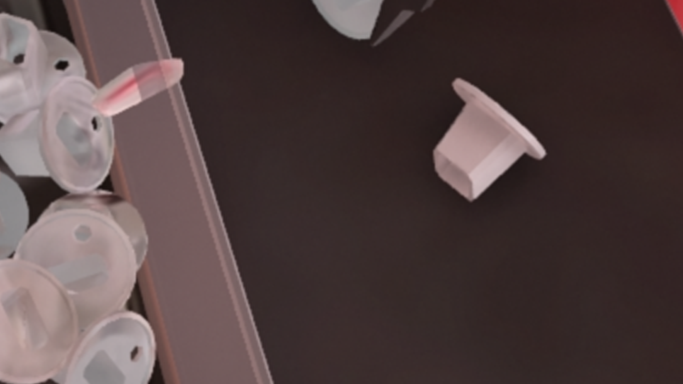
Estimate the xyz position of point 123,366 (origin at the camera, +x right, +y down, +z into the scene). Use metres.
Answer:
(-0.059, 0.047, 0.405)

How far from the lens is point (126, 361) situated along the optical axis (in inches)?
15.97

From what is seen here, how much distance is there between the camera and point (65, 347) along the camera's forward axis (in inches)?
15.48

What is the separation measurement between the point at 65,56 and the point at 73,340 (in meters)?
0.105

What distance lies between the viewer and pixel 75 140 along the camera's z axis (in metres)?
0.439

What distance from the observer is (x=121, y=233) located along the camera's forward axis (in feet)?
1.333

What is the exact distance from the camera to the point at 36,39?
1.463 ft

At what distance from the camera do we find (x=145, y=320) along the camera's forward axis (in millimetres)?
406

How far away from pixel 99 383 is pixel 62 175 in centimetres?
6.0

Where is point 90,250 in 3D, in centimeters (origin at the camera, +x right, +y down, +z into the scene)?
(-6.7, 1.6, 40.6)

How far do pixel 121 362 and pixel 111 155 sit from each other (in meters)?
0.070

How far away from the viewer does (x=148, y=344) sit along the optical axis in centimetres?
41.1

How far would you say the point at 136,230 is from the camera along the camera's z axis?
43.4 centimetres

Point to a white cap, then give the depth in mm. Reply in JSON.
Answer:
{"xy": [94, 357], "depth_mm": 410}

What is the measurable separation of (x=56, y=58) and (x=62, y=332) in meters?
0.102

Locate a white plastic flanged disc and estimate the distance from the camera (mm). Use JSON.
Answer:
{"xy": [464, 153], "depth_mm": 443}
